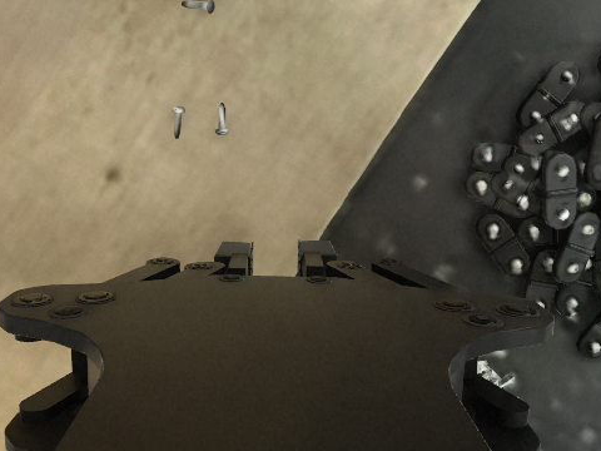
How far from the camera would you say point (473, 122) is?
0.197 metres

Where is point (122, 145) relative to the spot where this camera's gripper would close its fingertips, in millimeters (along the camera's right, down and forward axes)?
(-48, -36, 16)

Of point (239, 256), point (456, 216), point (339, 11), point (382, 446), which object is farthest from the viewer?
point (456, 216)

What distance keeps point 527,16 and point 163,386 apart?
168 mm

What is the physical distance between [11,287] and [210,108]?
0.284 feet

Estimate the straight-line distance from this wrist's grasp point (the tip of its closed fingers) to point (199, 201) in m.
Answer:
0.037

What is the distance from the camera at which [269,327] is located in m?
0.092

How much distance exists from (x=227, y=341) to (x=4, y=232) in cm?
13.8

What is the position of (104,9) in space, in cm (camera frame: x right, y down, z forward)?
(-5.8, -6.4, 18.2)

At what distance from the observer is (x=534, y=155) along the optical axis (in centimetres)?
19.6

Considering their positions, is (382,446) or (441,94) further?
(441,94)

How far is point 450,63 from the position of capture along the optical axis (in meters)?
0.193

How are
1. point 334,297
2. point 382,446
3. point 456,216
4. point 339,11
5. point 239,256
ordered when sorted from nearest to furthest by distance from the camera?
point 382,446 < point 334,297 < point 239,256 < point 339,11 < point 456,216

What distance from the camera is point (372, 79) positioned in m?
0.186

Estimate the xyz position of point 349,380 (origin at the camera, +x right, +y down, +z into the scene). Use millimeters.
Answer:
(6, 19, 75)

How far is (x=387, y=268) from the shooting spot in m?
0.139

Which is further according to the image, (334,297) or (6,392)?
(6,392)

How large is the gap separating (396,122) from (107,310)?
118 millimetres

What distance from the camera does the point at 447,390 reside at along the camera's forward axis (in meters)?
0.074

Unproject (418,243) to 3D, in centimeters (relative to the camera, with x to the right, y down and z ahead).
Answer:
(3.8, 0.6, 20.4)

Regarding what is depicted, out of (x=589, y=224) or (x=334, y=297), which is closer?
(x=334, y=297)

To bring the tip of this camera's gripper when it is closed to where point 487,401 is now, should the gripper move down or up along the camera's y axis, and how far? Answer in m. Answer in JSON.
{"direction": "down", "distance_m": 0.019}

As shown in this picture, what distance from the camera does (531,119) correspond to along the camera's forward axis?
0.193 metres

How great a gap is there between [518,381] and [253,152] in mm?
119

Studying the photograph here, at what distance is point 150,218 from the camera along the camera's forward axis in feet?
0.639

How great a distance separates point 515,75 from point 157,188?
0.116 m

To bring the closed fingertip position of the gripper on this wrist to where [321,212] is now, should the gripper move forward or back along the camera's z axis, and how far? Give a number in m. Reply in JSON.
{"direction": "forward", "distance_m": 0.020}
